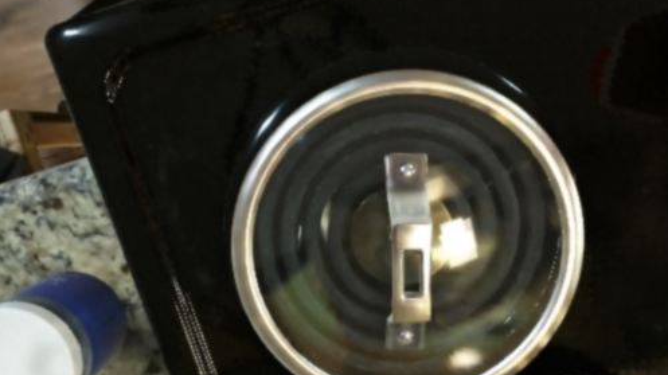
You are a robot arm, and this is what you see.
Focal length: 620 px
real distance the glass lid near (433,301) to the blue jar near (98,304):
19.6 centimeters.
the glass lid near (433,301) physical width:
17.6 centimeters.
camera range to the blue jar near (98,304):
36.3 centimeters.
